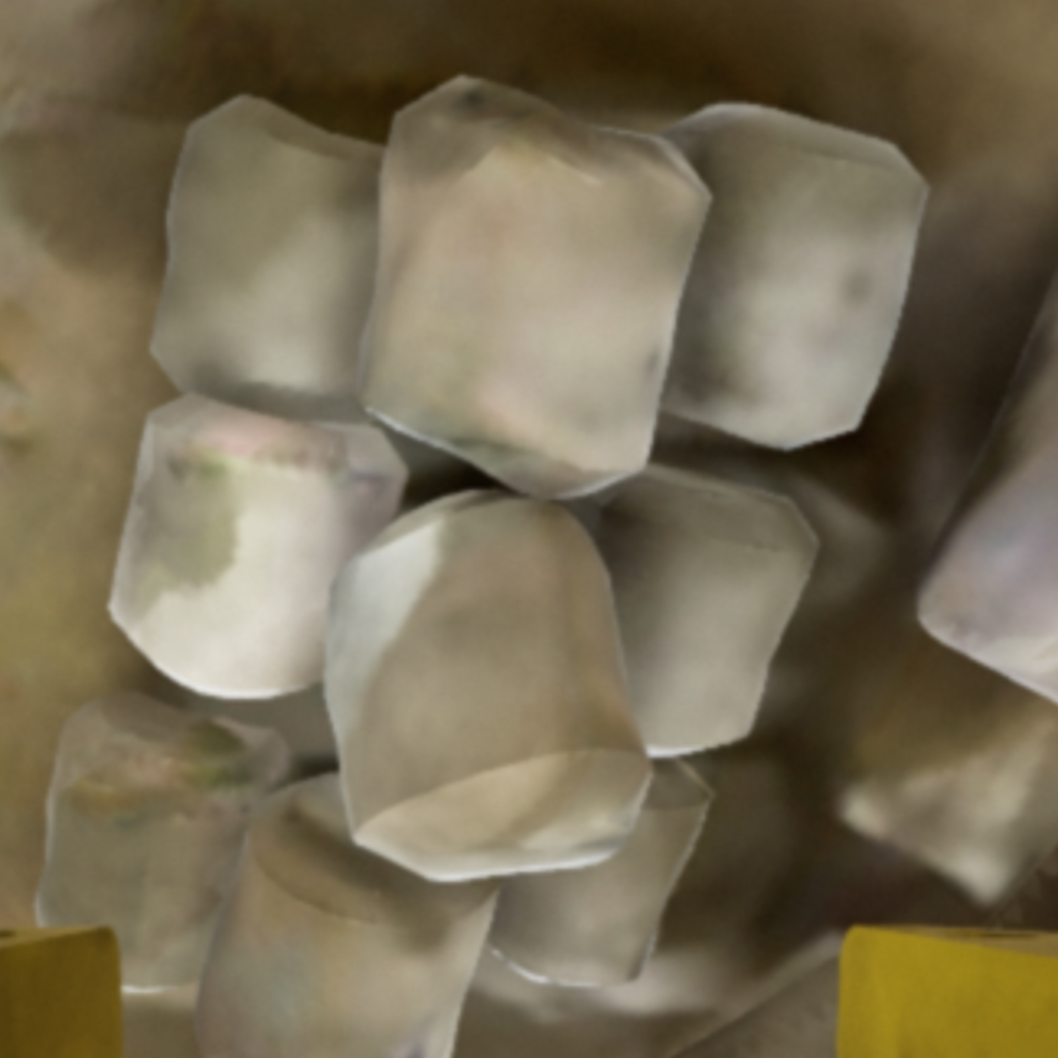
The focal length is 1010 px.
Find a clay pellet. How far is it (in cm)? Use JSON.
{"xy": [504, 680], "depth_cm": 12.1}
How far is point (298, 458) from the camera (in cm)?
14.5
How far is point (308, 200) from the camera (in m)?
0.141
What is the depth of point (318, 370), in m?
0.147
